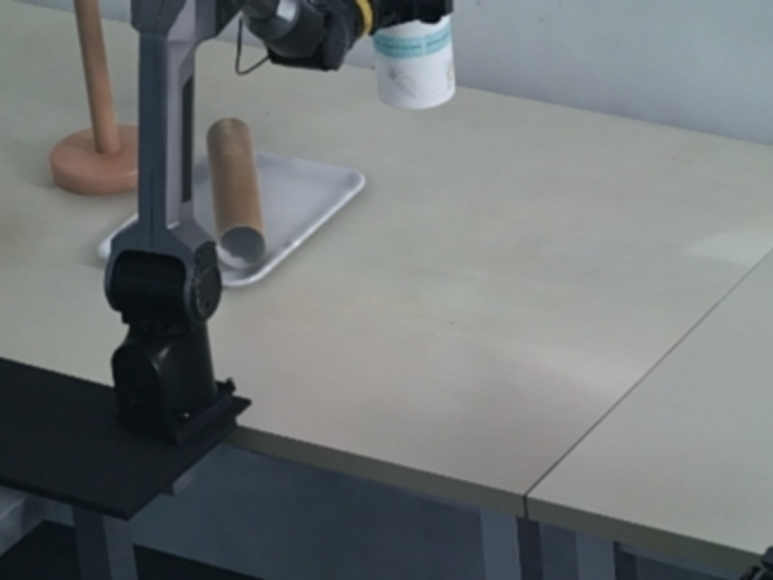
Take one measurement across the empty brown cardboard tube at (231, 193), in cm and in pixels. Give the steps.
Physical span ≈ 4.9 cm
Opposite edges: (211, 196), (259, 190)
Span in the image = √((259 - 211)² + (196 - 190)²) = 48 px
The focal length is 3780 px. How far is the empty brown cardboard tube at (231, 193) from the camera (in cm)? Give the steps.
Depth = focal length · physical span / span in the image = 3780 · 4.9 / 48 = 385.9 cm
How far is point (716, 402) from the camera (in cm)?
353.5
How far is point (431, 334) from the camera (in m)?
3.695
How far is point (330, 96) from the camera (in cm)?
417.3
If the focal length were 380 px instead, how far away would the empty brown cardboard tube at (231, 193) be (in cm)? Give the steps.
Depth = focal length · physical span / span in the image = 380 · 4.9 / 48 = 38.8 cm
